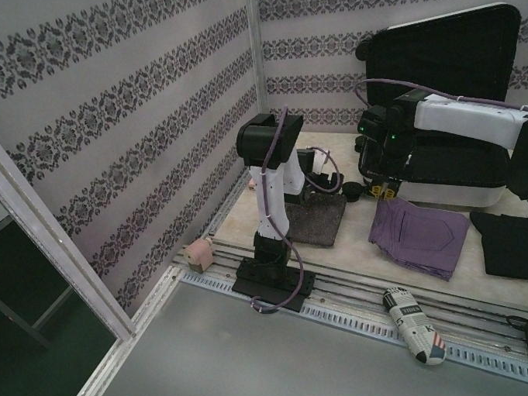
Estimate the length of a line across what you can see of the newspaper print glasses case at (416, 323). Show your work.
Physical size ~ 6.4 cm
Edge pixels: (401, 334), (427, 317)
Apparent size = sqrt((427 - 401)**2 + (334 - 317)**2) = 31 px
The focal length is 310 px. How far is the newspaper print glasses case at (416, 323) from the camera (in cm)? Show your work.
Depth = focal length * physical size / apparent size = 310 * 6.4 / 31 = 64.0 cm
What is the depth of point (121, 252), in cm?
75.5
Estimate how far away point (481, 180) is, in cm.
92.3
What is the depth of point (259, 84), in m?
1.290
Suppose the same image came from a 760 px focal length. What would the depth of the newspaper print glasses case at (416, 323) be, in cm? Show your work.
Depth = focal length * physical size / apparent size = 760 * 6.4 / 31 = 156.9 cm
